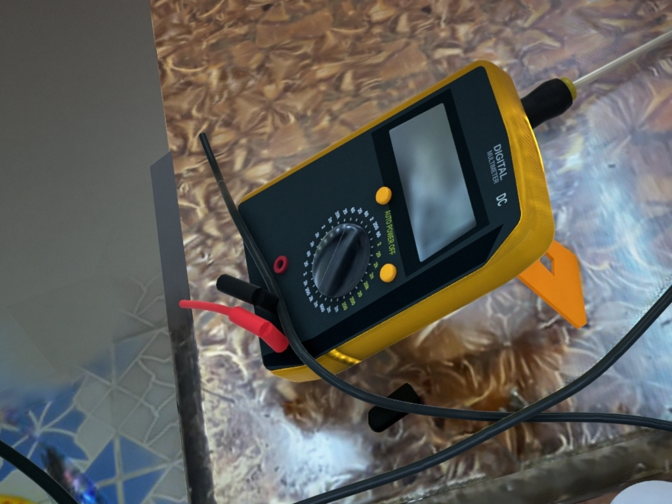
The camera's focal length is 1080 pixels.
Ranking the power cord at (635, 334) and the long screwdriver at (546, 96) by depth, the farther comes out as the long screwdriver.
Ranking pixel (279, 191) and pixel (434, 294) by depth, the farther comes out as pixel (279, 191).
Ranking the yellow multimeter at (427, 162) and pixel (265, 189) by depth, the farther comes out as pixel (265, 189).
